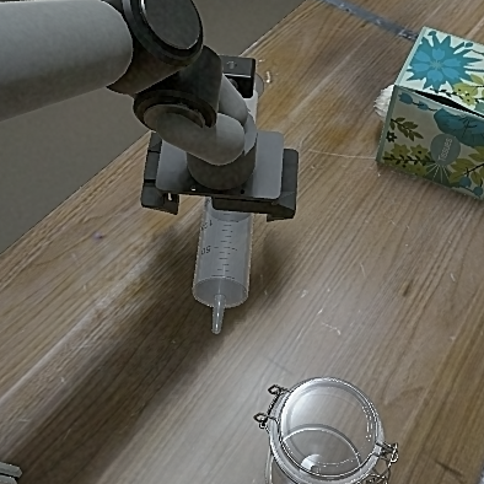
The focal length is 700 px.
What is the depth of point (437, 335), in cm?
63.3
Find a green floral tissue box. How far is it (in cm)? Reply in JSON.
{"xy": [429, 118], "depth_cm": 69.8}
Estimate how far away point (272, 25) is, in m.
2.369
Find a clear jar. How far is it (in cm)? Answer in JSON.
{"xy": [329, 424], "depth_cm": 47.7}
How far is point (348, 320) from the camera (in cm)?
63.4
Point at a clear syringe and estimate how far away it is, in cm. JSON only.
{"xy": [226, 240], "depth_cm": 62.1}
